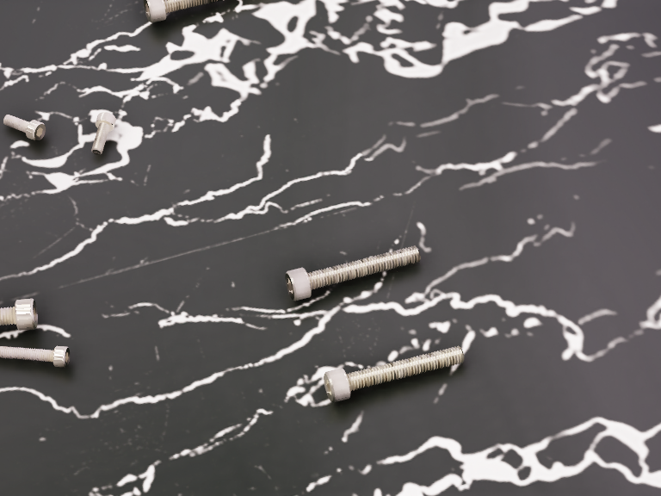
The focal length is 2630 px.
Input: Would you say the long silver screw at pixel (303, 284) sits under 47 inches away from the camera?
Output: Yes
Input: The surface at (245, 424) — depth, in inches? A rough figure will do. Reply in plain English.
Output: The z-distance from the camera to the surface at (245, 424) is 33 inches.
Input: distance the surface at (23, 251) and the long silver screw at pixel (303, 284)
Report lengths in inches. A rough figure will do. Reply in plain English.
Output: The vector from the surface at (23, 251) to the long silver screw at pixel (303, 284) has a length of 4 inches.
